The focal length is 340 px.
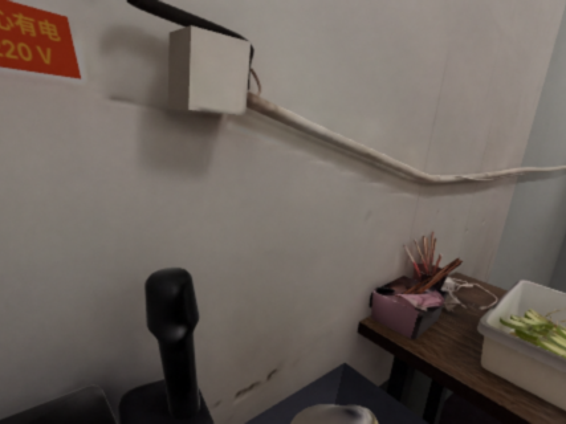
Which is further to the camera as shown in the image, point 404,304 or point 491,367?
point 404,304

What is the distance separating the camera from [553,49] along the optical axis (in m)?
1.372

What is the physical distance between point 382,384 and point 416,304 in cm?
45.0

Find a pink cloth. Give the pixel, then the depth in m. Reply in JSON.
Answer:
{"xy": [423, 301], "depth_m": 0.822}

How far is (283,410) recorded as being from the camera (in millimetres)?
706

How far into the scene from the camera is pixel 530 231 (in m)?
1.923

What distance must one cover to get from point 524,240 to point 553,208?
512 mm

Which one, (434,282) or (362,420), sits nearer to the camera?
(362,420)

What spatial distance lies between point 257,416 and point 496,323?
566mm

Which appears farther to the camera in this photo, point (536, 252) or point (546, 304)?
point (536, 252)

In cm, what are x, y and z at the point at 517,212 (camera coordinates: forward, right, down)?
(164.2, 109.7, 0.2)

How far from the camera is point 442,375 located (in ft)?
2.380

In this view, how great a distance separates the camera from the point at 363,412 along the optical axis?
0.537 m

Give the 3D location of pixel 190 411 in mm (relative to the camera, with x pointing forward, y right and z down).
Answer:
(378, -105, 223)

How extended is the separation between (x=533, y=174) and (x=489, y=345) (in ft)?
4.199

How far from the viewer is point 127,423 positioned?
36.4 centimetres

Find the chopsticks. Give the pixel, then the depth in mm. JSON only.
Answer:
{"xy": [428, 260], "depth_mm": 1003}

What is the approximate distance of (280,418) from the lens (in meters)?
0.686

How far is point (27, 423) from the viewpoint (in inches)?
13.48
